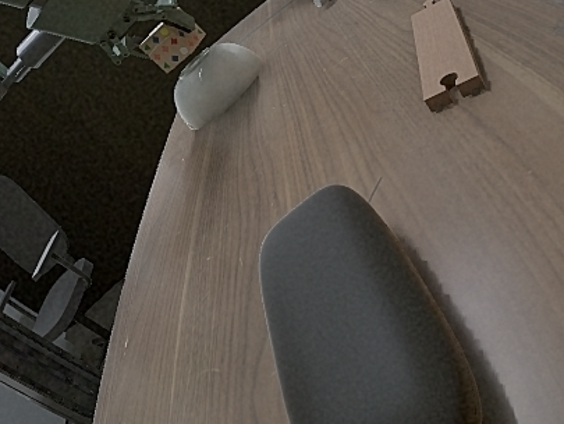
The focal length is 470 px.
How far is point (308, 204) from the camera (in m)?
0.23
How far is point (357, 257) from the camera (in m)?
0.18
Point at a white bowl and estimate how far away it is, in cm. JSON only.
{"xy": [227, 78], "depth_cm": 55.5}
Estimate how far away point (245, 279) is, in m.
0.31
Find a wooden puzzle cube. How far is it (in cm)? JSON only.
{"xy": [167, 56], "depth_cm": 55.7}
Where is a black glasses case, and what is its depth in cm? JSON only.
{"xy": [340, 306], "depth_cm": 16.9}
